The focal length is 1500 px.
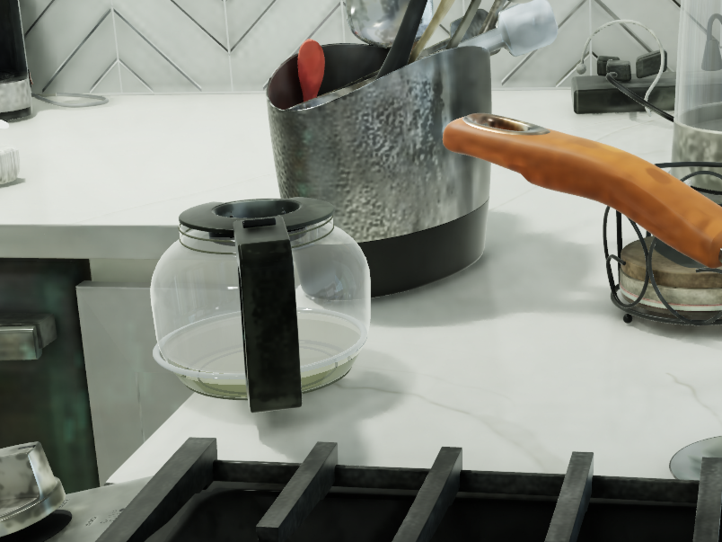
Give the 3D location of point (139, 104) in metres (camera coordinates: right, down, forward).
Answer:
(-0.272, -0.204, 1.860)

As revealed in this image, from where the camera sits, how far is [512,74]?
179.9 centimetres

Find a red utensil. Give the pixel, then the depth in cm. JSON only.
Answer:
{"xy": [307, 76], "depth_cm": 106.2}

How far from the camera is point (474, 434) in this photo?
786 millimetres

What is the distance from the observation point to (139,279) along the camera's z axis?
1323 mm

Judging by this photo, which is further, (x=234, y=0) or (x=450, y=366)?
(x=234, y=0)

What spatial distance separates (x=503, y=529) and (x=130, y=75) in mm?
1347

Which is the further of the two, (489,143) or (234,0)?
(234,0)

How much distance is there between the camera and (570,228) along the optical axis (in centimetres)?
117.4

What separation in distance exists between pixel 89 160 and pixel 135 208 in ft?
0.776

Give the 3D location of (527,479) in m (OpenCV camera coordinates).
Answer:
(0.076, 0.095, 0.676)

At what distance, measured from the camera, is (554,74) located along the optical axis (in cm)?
178.6

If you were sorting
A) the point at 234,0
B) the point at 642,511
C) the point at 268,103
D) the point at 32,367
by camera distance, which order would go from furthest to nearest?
the point at 234,0 > the point at 32,367 > the point at 268,103 > the point at 642,511

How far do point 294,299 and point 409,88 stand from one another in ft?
0.855

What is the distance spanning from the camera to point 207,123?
1.708m

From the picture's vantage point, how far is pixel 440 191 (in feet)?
3.380

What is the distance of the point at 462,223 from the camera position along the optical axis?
1.060 metres

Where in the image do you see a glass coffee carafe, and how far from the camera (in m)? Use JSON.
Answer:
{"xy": [257, 269], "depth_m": 0.774}

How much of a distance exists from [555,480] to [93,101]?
4.397 ft
